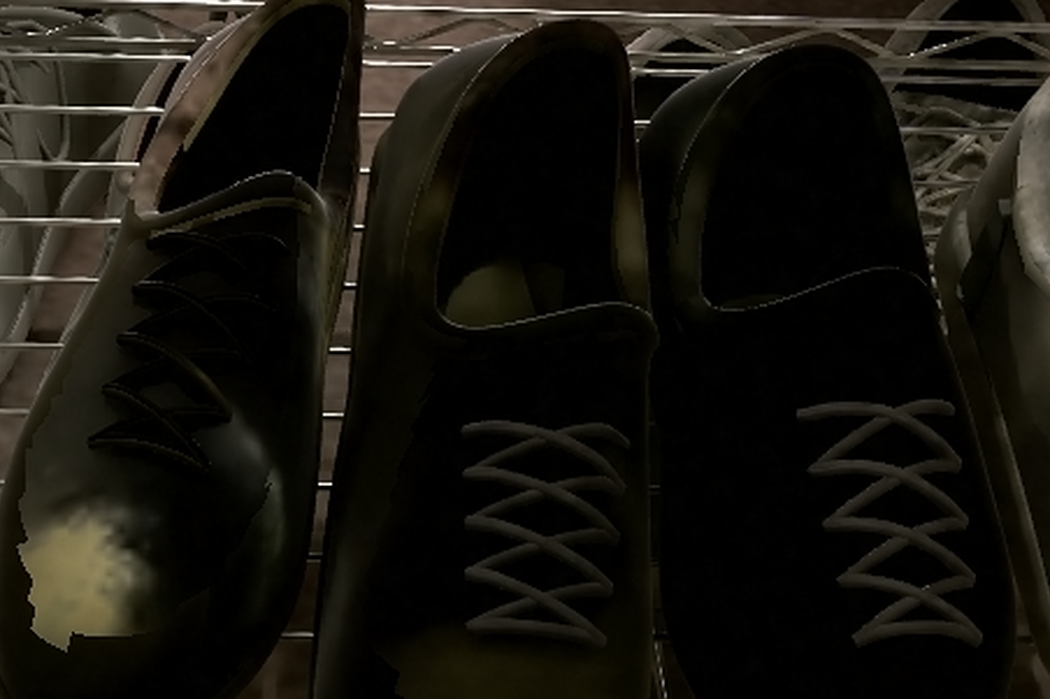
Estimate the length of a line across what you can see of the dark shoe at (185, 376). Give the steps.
Physical size ~ 8.1 cm
Edge pixels: (58, 353), (322, 402)
Size in the image = sqrt((322 - 58)**2 + (402 - 353)**2) = 269 px
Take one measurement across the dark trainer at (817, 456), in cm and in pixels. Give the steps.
Physical size ~ 10.1 cm
Edge pixels: (660, 497), (973, 417)
Size in the image = sqrt((973 - 660)**2 + (497 - 417)**2) = 323 px
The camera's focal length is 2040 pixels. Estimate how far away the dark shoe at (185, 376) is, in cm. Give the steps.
Distance = focal length * physical size / size in the image = 2040 * 8.1 / 269 = 61.4 cm
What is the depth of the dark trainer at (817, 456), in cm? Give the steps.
Distance = focal length * physical size / size in the image = 2040 * 10.1 / 323 = 63.8 cm
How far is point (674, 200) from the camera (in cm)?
63.7
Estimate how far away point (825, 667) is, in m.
0.562
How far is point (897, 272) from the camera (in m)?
0.586
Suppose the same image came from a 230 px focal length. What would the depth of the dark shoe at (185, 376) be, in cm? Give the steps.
Distance = focal length * physical size / size in the image = 230 * 8.1 / 269 = 6.9 cm
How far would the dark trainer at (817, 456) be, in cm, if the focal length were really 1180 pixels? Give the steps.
Distance = focal length * physical size / size in the image = 1180 * 10.1 / 323 = 36.9 cm
